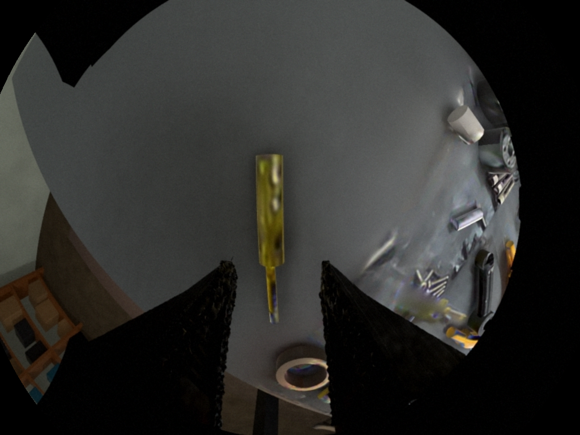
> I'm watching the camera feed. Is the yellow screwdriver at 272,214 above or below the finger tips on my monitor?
above
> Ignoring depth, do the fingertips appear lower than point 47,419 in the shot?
no
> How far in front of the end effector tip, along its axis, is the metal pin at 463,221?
approx. 3.7 cm
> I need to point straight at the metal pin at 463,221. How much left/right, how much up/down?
14.3 cm right, 0.6 cm up
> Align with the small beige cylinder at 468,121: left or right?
right
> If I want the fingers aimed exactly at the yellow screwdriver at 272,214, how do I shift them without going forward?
0.3 cm left, 1.5 cm up
